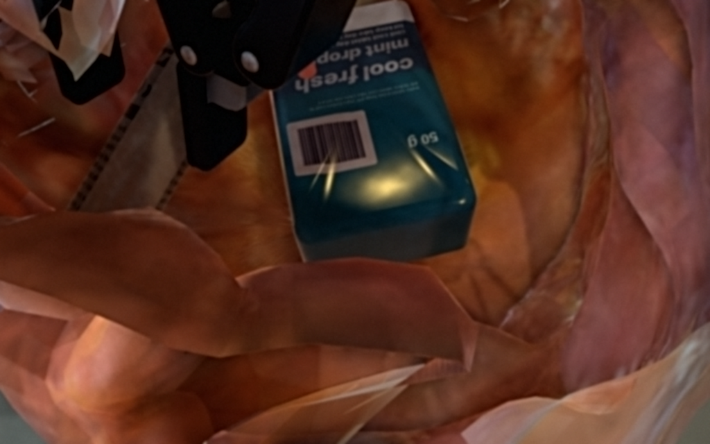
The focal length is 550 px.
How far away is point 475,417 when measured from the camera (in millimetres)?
126

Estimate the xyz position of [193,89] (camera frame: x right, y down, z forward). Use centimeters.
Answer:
(-4.2, -3.4, 14.2)

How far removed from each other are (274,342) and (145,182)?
0.386 feet

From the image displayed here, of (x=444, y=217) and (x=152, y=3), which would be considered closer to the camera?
(x=444, y=217)

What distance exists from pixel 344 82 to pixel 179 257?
119mm

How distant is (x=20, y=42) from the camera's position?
0.16 m

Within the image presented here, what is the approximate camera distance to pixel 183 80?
0.14 metres

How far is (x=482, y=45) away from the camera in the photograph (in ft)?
0.77

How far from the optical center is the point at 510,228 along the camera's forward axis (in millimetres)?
207

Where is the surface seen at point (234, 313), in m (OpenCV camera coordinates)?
(-0.020, 0.015, 0.090)

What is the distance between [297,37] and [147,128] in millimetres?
94

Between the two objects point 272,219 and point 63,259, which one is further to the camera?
point 272,219

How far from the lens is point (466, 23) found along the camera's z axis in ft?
0.77

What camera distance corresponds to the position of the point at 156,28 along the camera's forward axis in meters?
0.21

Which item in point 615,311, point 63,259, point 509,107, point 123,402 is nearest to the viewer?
point 63,259

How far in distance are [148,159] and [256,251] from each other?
0.05 meters

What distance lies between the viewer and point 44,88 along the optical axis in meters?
0.20

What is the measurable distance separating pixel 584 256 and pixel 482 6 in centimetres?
9.8

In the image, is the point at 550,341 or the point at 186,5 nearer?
the point at 186,5

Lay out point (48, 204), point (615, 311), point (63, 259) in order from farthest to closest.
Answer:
point (48, 204) → point (615, 311) → point (63, 259)

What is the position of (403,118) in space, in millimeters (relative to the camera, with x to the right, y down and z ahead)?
(16, -34, 184)

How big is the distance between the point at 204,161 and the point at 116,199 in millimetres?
43

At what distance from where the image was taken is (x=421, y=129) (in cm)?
18.1
